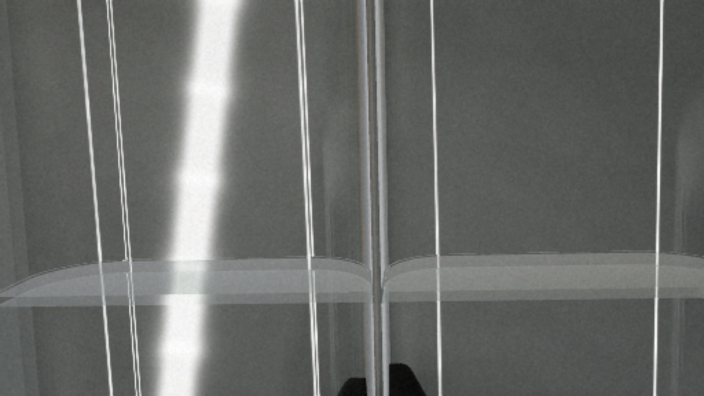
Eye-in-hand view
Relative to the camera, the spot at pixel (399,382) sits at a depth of 9.6 centimetres.
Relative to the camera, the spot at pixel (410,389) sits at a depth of 9.4 centimetres.
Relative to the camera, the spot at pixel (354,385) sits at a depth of 10.3 centimetres.
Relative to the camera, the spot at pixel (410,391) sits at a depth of 9.3 centimetres.
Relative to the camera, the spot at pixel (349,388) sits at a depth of 10.2 centimetres.
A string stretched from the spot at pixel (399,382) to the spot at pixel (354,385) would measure 1.0 centimetres.
